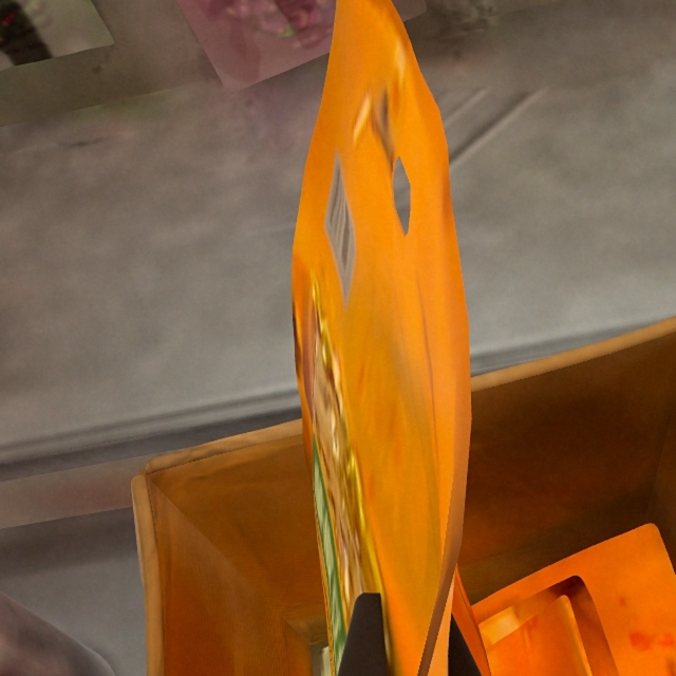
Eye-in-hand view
Input: What distance separates the orange packet at pixel [387, 523] from the camera?
1) 7.1 centimeters
2) 4.2 centimeters
3) 12.0 centimeters
4) 2.5 centimeters
Output: 3) 12.0 centimeters
Input: Between the surface at [563, 557] and the surface at [410, 90], what's closest to the camera?
1) the surface at [410, 90]
2) the surface at [563, 557]
Output: 1) the surface at [410, 90]
Input: How much distance separates the camera from the surface at [528, 600]?
1) 75.8 centimeters
2) 16.8 centimeters
3) 35.7 centimeters
Output: 3) 35.7 centimeters
Input: What distance separates the surface at [580, 372] from the orange packet at pixel [387, 523]?
1) 38.6 centimeters
2) 123.0 centimeters
3) 68.9 centimeters
4) 21.7 centimeters
Output: 4) 21.7 centimeters
